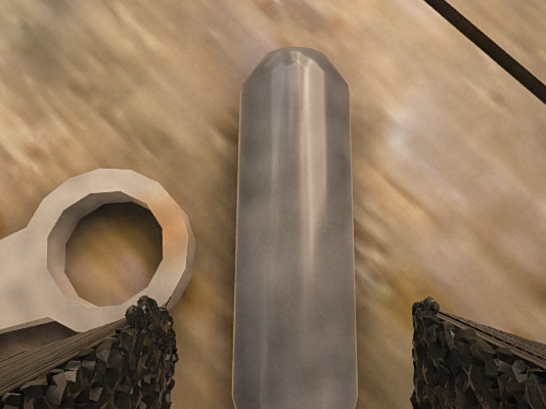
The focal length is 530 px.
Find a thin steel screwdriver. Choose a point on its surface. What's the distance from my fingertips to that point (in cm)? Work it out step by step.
Where the fingertips would meet: pixel (290, 338), depth ≈ 10.2 cm
Thin steel screwdriver: pixel (280, 225), depth ≈ 9.7 cm
Forward = object depth - fingertip depth = 9.7 - 10.2 = -0.5 cm
Right of the fingertips ≈ -0.2 cm
Down from the fingertips ≈ -2.2 cm
Straight-line distance = √(forward² + right² + down²) = √((-0.5)² + (-0.2)² + (-2.2)²) = 2.3 cm
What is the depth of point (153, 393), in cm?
8.9
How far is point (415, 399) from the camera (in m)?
0.098
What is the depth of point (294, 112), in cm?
10.2
